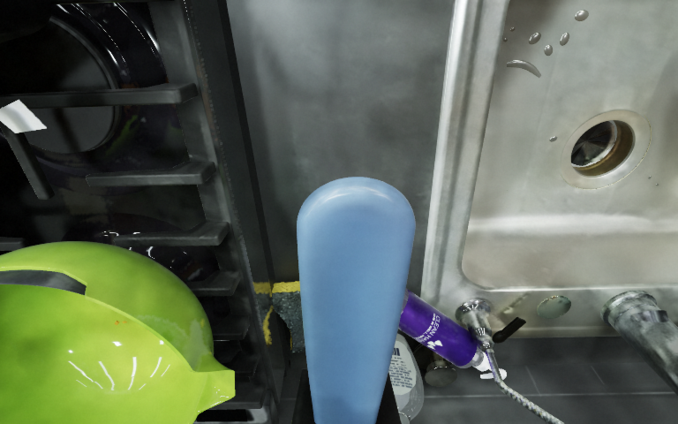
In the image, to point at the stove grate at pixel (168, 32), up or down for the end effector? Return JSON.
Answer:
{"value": "up"}
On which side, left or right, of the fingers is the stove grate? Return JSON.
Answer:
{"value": "left"}
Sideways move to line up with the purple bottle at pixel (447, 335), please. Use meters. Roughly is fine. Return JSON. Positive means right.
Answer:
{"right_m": 0.13}
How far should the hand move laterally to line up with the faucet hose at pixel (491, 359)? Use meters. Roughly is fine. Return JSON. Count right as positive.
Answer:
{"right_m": 0.18}
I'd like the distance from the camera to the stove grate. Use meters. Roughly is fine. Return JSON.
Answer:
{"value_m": 0.23}
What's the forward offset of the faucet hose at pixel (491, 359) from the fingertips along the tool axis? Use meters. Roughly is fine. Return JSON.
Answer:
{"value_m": 0.27}
